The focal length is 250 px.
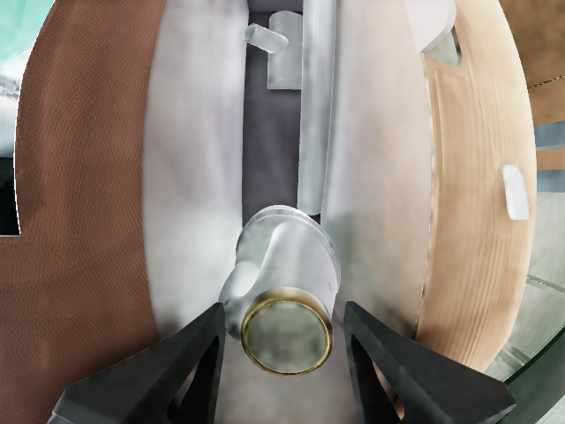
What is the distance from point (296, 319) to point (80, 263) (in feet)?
0.223

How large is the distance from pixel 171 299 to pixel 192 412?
45 millimetres

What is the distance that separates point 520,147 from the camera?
2.94 inches

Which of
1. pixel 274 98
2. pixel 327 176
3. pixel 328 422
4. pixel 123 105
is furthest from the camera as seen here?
pixel 274 98

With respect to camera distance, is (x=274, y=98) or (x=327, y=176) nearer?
(x=327, y=176)

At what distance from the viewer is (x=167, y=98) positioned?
7.9 centimetres

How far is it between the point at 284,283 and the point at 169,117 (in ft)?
0.245

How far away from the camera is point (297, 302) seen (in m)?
0.081

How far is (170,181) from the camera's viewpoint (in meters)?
0.088

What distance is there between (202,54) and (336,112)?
0.372 feet

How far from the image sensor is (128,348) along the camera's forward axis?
0.192 feet

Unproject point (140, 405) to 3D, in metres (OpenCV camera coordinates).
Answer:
(-0.029, 0.039, 0.035)

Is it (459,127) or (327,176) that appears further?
(327,176)

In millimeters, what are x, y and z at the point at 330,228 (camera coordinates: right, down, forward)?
(42, 14, 218)

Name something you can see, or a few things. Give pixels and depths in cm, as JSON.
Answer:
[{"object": "long grey bar", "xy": [313, 96], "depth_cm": 18.8}]

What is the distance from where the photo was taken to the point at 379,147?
106 mm

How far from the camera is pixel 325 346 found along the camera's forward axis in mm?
83

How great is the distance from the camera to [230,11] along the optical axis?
158 mm
